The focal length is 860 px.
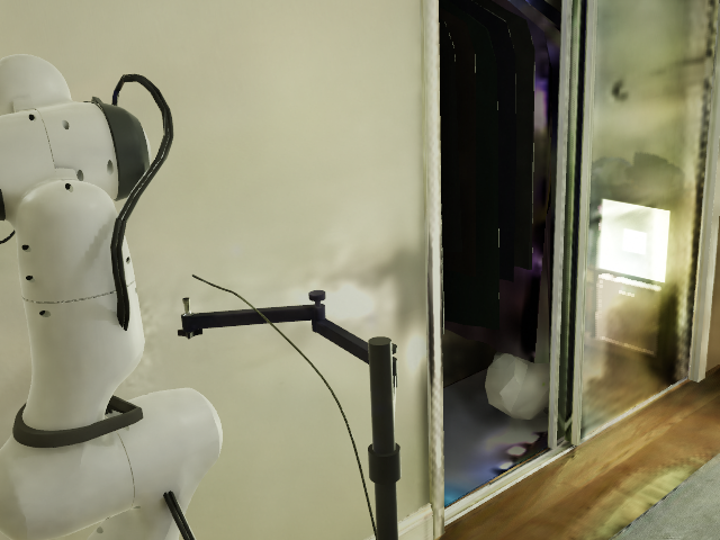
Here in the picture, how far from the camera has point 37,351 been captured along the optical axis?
2.771 ft

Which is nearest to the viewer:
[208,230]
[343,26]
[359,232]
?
[208,230]

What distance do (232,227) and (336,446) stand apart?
2.367 ft

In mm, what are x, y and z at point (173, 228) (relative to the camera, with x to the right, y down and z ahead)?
(-405, -89, 1867)

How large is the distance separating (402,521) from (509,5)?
5.662 feet

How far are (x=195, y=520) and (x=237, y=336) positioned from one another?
0.456 meters

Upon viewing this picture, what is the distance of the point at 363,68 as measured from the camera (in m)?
2.134

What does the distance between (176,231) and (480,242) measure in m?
1.273

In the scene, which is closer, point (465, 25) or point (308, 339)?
point (308, 339)

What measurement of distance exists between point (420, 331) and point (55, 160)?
1.699 metres

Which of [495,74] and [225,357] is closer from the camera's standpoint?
[225,357]

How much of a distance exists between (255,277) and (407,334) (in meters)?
0.576

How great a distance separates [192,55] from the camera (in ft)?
5.955

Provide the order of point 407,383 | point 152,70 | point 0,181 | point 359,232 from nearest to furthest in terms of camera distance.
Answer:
1. point 0,181
2. point 152,70
3. point 359,232
4. point 407,383

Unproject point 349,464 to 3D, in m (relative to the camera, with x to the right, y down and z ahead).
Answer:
(-0.030, 0.539, 2.382)

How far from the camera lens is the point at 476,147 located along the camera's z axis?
2767 millimetres

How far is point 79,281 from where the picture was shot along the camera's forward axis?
818 millimetres

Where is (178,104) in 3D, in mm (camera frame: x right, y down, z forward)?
(-385, -351, 1815)

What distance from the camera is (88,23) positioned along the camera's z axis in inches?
65.09

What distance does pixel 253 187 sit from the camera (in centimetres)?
198.5

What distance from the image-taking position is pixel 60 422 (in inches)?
32.95

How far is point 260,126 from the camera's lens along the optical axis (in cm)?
196.4
